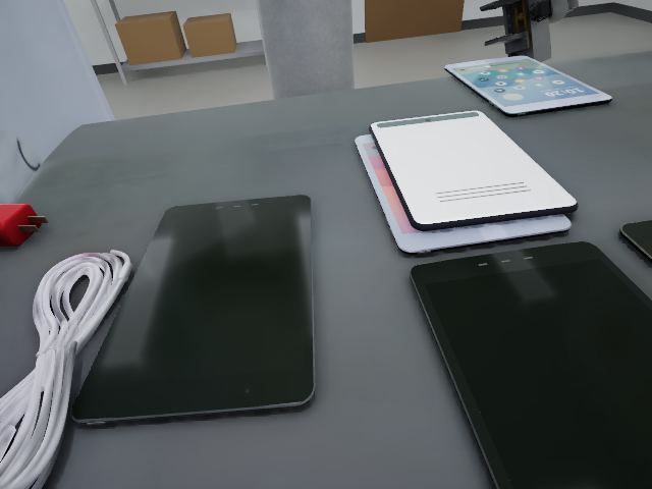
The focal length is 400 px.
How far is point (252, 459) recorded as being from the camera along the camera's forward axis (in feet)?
0.636

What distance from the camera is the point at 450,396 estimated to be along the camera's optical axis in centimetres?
21.0

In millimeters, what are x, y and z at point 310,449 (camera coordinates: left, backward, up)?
(8, -195, -101)

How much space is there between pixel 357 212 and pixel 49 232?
279mm

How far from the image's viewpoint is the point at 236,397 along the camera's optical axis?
0.698ft

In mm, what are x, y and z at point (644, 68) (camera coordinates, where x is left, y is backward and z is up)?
(-442, -550, 244)

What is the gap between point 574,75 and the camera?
55.1 cm

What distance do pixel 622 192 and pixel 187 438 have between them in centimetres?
37.8

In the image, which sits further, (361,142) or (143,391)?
(361,142)

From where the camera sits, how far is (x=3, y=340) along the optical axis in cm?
26.6

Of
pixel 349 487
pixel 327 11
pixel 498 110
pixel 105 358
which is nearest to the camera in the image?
pixel 349 487

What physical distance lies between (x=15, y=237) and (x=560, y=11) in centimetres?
93.5

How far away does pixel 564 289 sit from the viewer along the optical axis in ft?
0.824

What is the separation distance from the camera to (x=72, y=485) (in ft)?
0.629

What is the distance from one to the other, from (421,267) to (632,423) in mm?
137

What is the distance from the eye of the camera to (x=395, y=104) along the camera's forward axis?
0.525 m

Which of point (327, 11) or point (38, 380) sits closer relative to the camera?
point (38, 380)
